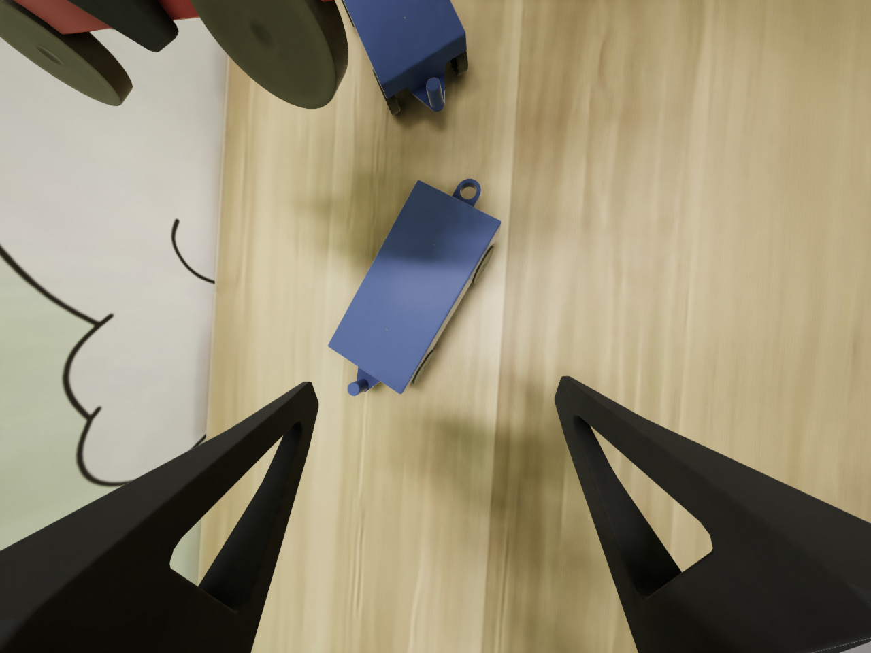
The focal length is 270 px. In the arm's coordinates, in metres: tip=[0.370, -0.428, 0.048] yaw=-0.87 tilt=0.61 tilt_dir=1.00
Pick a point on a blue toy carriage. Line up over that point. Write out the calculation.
Blue toy carriage: at (437, 236)
Spot straight below the gripper: (464, 356)
Offset right in the image ~ -0.014 m
Offset up in the image ~ 0.095 m
Image right, in the arm's axes = (cos(yaw), sin(yaw)) = (cos(-0.87), sin(-0.87)) = (0.645, -0.764)
Image up, in the arm's axes = (-sin(yaw), cos(yaw)) = (0.764, 0.645)
Move = offset right * image right + offset up * image up = -0.014 * (0.645, -0.764) + 0.095 * (0.764, 0.645) = (0.064, 0.072) m
Target = tip + move = (0.370, -0.428) + (0.064, 0.072) = (0.434, -0.356) m
Length of the move = sqrt(0.064**2 + 0.072**2) = 0.096 m
Lined up to begin with (within 0.02 m)? 0.096 >= 0.02, so no
